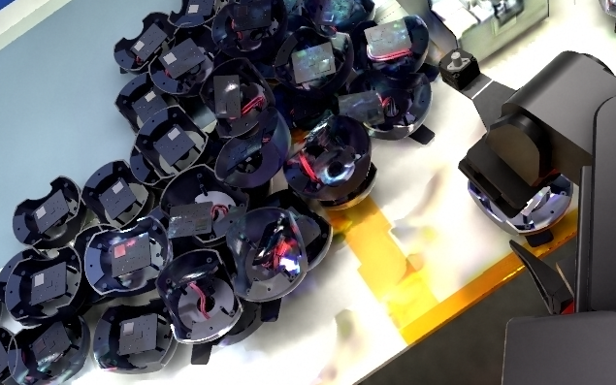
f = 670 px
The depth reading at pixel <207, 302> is 75 cm.
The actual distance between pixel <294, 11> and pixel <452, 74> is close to 38 cm.
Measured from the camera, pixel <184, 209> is 76 cm away.
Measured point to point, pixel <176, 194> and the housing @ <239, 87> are 15 cm apart.
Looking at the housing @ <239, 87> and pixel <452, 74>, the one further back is the housing @ <239, 87>.
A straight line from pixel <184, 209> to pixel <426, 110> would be 30 cm long.
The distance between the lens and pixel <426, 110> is 76 cm.
